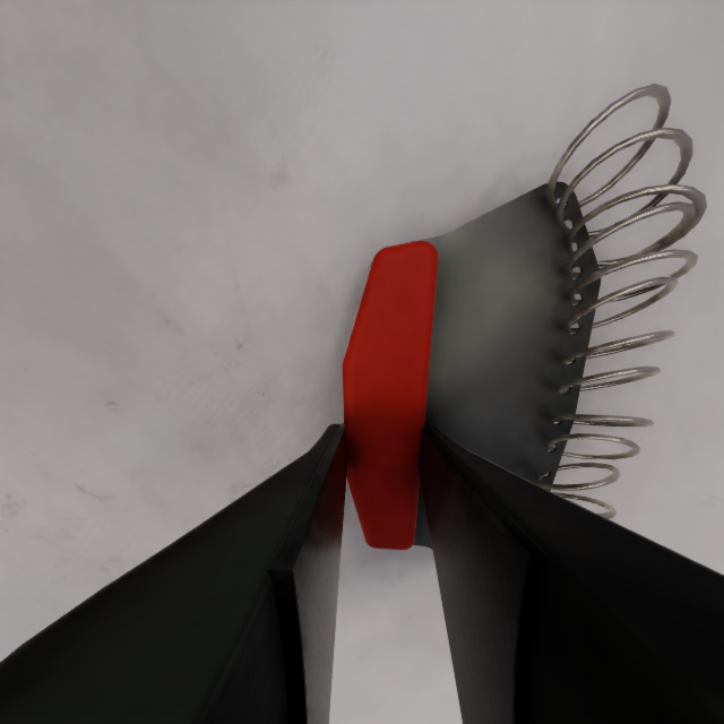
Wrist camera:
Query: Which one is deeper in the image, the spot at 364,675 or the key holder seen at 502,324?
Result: spot at 364,675
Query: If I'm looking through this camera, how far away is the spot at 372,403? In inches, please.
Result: 3.3
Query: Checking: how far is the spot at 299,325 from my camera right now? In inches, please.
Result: 4.4
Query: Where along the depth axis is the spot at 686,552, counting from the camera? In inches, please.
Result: 5.7
